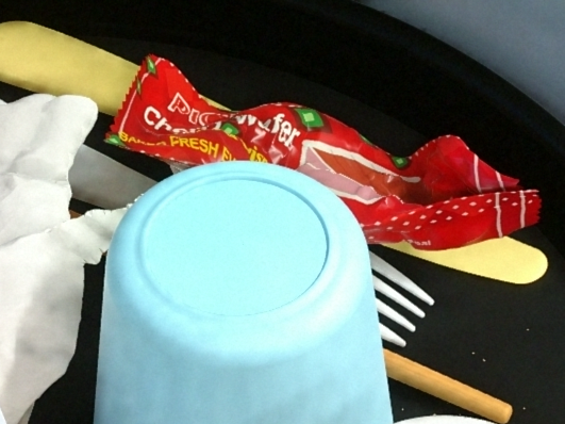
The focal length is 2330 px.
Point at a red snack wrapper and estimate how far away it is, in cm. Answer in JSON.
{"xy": [424, 206], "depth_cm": 60.8}
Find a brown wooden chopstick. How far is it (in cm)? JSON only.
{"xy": [450, 394], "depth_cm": 58.0}
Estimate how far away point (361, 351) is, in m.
0.513
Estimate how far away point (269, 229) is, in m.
0.512
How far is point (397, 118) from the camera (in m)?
0.650
